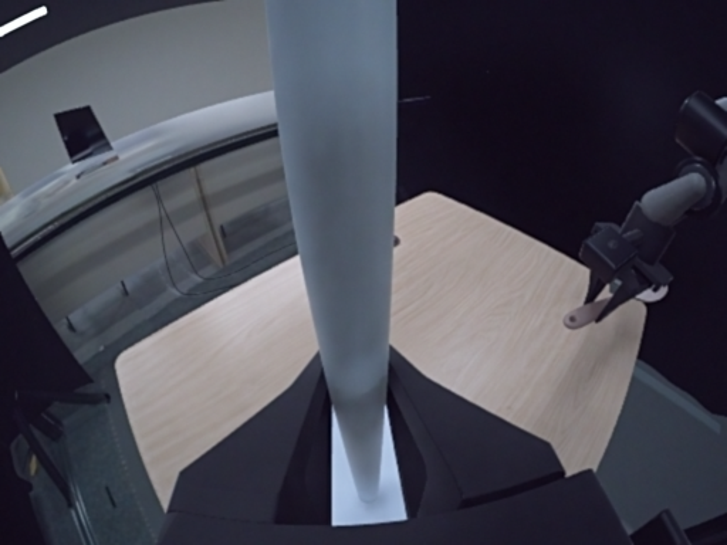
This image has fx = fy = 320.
what is distance of the spot at (368,391) to the camera
Depth: 0.086 metres.
Is the spot at (274,461) or is the spot at (649,234) the farther one from the camera?
I think the spot at (649,234).
What's the range from the camera to the spot at (367,479)?
That's 0.161 metres.
Is the spot at (371,266) further back in the scene than the spot at (335,373)? (Y/N)
N.
